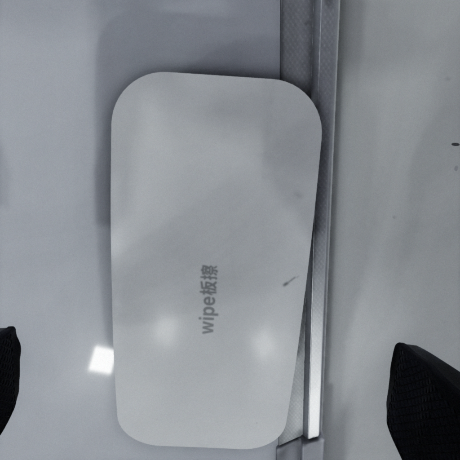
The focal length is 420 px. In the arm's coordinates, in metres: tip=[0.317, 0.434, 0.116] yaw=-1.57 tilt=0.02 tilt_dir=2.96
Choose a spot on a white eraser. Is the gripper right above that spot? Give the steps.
White eraser: at (174, 283)
Spot straight below the gripper: (211, 333)
Error right in the picture ≈ -0.012 m
Error up in the picture ≈ 0.017 m
Picture right, in the arm's axes = (cos(yaw), sin(yaw)) = (cos(-1.57), sin(-1.57)) = (0.001, -1.000)
Picture up, in the arm's axes = (-sin(yaw), cos(yaw)) = (1.000, 0.001)
Move = error right × picture right + error up × picture up = -0.012 × (0.001, -1.000) + 0.017 × (1.000, 0.001) = (0.017, 0.012) m
Goal = tip + move = (0.317, 0.434) + (0.017, 0.012) = (0.334, 0.446) m
Length of the move = √(0.017² + 0.012²) = 0.021 m
Lined up (within 0.02 m)? 0.021 ≥ 0.02, so no
